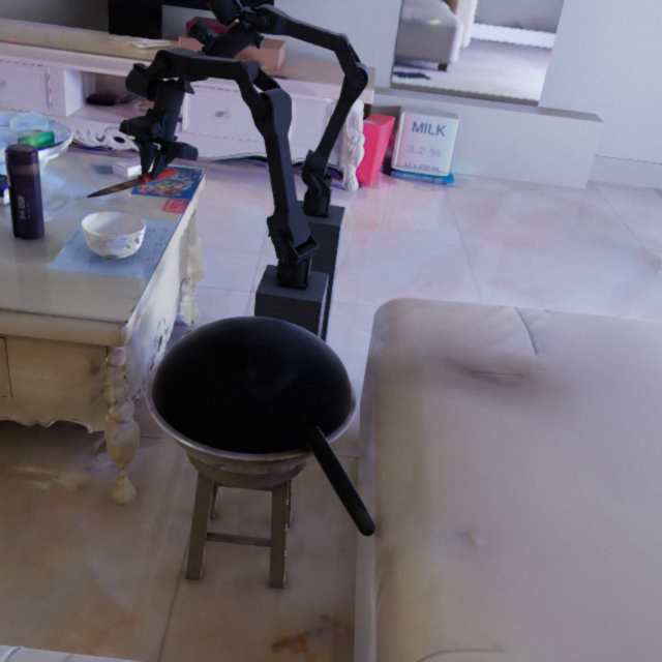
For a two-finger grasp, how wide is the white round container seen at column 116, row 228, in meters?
About 0.11 meters.
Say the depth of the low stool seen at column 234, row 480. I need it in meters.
About 1.32 meters.
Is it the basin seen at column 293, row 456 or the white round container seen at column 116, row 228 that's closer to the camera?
The basin.
